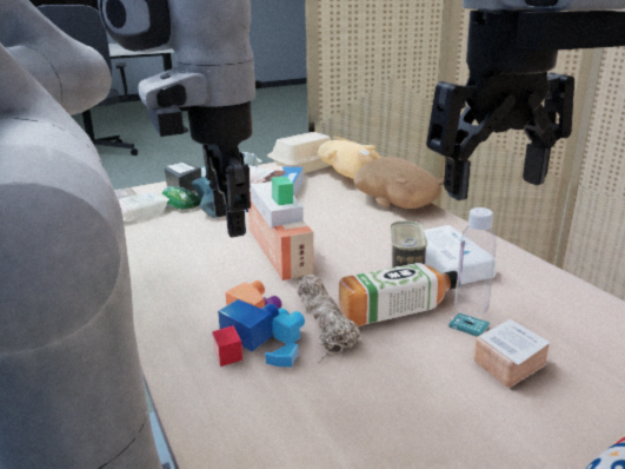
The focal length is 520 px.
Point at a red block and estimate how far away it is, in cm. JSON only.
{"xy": [231, 351], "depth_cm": 69.0}
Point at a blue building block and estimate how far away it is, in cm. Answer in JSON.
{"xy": [252, 336], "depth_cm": 71.2}
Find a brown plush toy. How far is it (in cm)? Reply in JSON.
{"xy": [421, 185], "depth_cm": 112.2}
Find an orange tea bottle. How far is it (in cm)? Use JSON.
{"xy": [373, 292], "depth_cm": 75.7}
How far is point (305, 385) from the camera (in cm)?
65.9
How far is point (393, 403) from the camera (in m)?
0.63
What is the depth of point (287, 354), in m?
0.69
